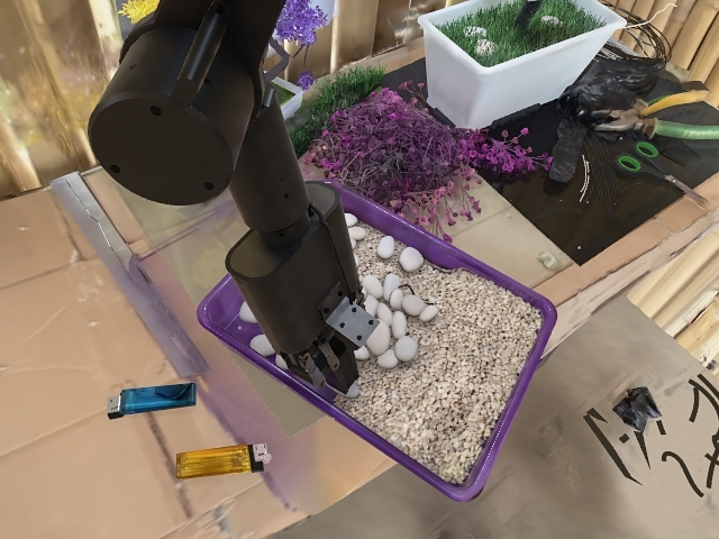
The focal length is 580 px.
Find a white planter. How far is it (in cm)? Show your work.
Location: (499, 90)
Endpoints: (427, 70), (598, 51)
Span in the image = sqrt((598 - 427)**2 + (70 - 51)**2) = 172 px
True span ~ 23.6 cm
Distance = focal length * true span / span in the image = 580 * 23.6 / 172 = 79.6 cm
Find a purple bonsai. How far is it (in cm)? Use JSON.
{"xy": [289, 94], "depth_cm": 77.2}
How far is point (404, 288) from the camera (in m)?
0.622
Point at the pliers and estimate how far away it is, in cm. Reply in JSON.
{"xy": [692, 133], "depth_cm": 79.2}
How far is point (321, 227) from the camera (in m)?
0.396
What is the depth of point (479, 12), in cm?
77.4
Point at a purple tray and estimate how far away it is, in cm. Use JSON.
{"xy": [226, 310], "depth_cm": 59.5}
